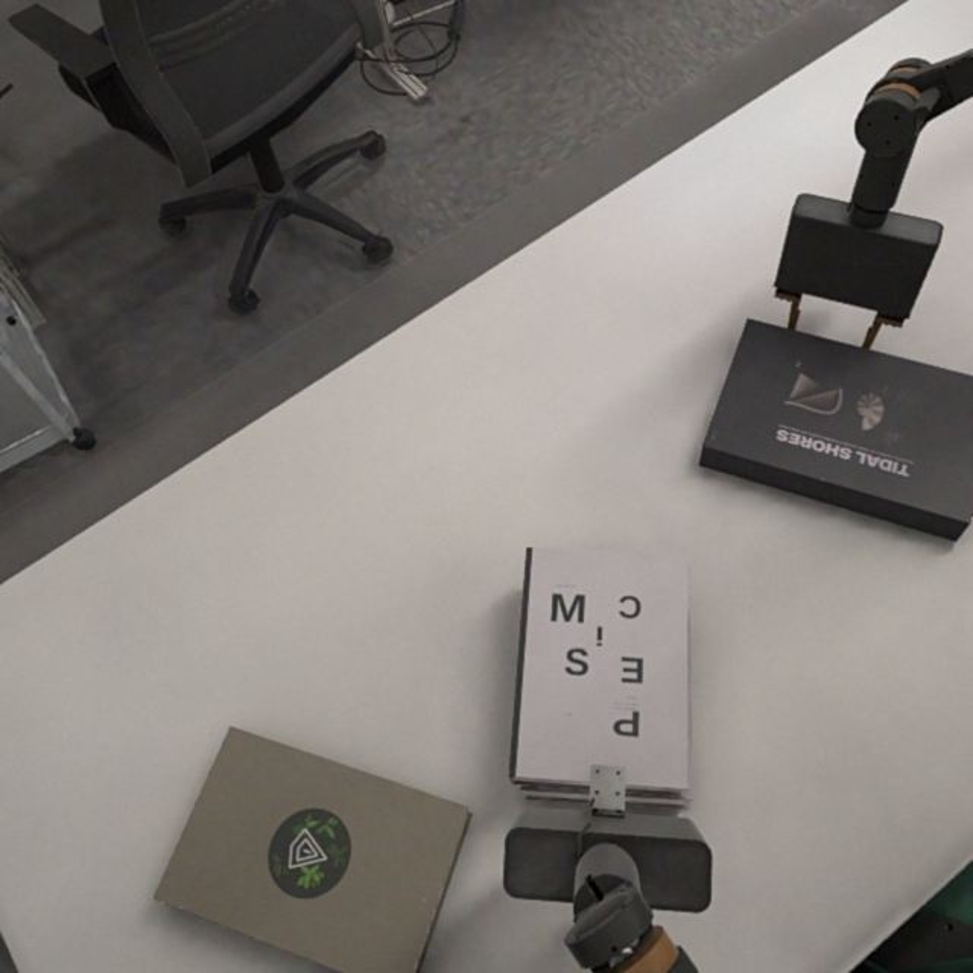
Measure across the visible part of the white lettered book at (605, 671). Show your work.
Actual span ≈ 15.2 cm
Opposite edges: (517, 668), (688, 675)
Span in the image = √((688 - 517)² + (675 - 668)²) = 171 px
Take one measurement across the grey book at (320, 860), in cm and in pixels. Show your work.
Actual span ≈ 24.5 cm
Opposite edges: (190, 816), (443, 902)
Span in the image = √((443 - 190)² + (902 - 816)²) = 267 px
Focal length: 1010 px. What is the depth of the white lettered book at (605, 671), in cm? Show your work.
Distance from the camera = focal length · actual span / span in the image = 1010 · 15.2 / 171 = 89.8 cm
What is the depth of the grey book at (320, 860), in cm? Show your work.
Distance from the camera = focal length · actual span / span in the image = 1010 · 24.5 / 267 = 92.7 cm
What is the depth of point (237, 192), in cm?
214.4
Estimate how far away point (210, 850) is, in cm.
90.7
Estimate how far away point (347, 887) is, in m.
0.882
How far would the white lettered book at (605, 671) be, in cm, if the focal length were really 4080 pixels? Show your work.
Distance from the camera = focal length · actual span / span in the image = 4080 · 15.2 / 171 = 362.7 cm
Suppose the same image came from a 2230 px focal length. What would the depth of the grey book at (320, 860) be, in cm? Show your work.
Distance from the camera = focal length · actual span / span in the image = 2230 · 24.5 / 267 = 204.6 cm
